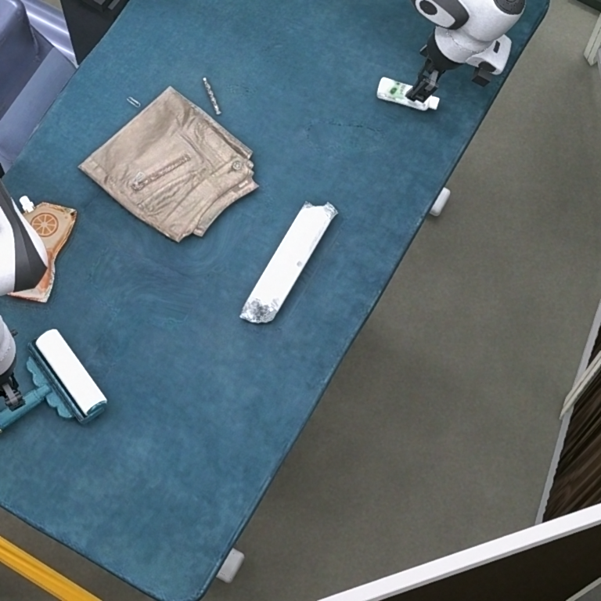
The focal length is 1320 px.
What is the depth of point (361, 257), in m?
2.353
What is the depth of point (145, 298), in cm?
231.8
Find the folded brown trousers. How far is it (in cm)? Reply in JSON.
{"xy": [177, 144], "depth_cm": 239.7}
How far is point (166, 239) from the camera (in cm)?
235.8
